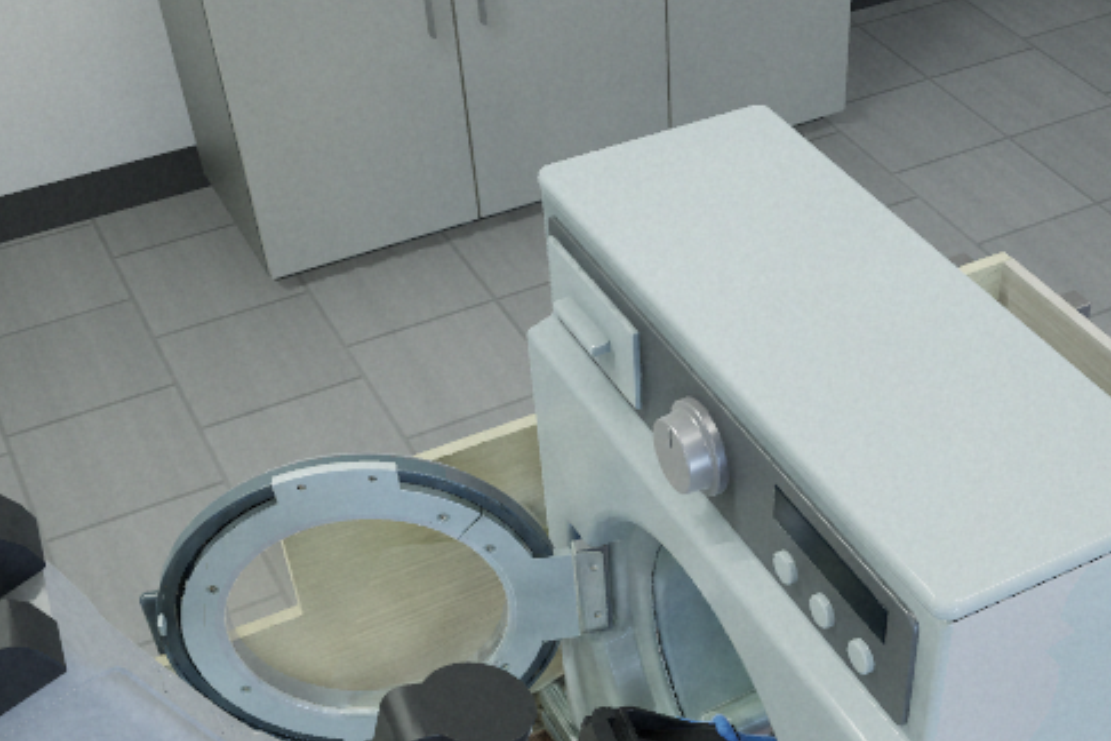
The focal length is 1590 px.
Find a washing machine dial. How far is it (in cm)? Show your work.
Position in the image: (698, 460)
Edges: (671, 411), (713, 496)
Span in pixels = √((713 − 671)² + (496 − 411)²) = 95 px
Real span ≈ 4.5 cm
Distance = focal length × real span / span in pixels = 1590 × 4.5 / 95 = 75.3 cm
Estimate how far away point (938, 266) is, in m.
0.777
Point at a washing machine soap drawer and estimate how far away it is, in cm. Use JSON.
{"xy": [593, 325], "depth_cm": 83.0}
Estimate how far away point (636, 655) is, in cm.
103.2
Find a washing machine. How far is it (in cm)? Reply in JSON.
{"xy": [1013, 513], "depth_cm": 65.2}
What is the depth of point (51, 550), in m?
2.583
